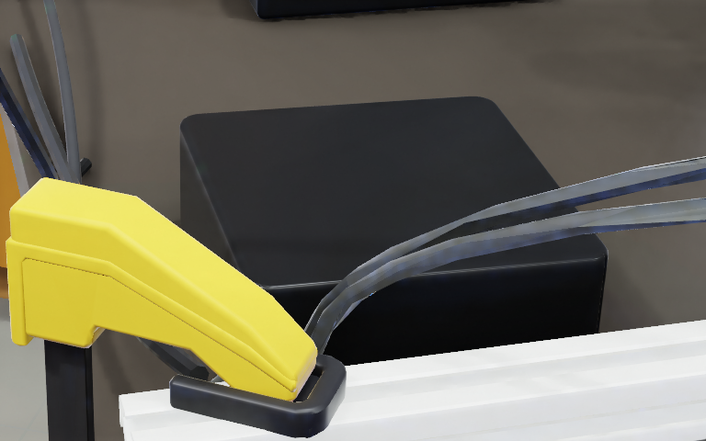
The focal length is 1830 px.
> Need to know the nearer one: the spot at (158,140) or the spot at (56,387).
spot at (56,387)
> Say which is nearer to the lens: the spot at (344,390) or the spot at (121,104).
spot at (344,390)
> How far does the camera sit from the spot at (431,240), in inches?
18.7
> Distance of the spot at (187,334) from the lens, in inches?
17.7
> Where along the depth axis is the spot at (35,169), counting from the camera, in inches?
26.2
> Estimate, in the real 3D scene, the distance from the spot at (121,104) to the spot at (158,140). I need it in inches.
1.4
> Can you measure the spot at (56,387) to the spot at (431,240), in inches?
4.2
